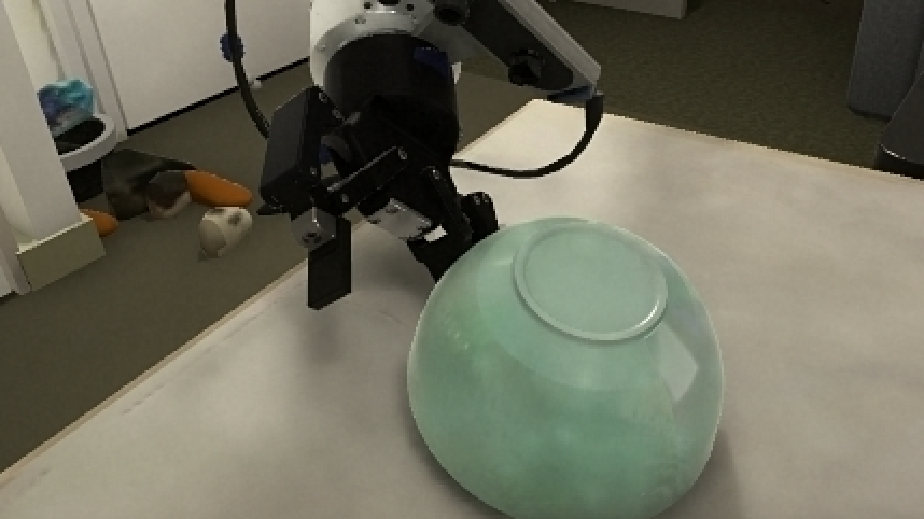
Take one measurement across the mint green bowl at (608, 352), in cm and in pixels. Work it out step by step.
True size ≈ 13.4 cm
Edges: (416, 335), (721, 411)
Size in pixels = √((721 − 416)² + (411 − 335)²) = 314 px
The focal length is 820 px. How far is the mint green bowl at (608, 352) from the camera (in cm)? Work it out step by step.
Depth = focal length × true size / size in pixels = 820 × 13.4 / 314 = 35.0 cm
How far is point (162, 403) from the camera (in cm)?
41.8
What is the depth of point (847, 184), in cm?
58.0
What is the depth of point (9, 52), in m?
1.65
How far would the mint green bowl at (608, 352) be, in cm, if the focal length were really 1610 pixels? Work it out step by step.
Depth = focal length × true size / size in pixels = 1610 × 13.4 / 314 = 68.7 cm
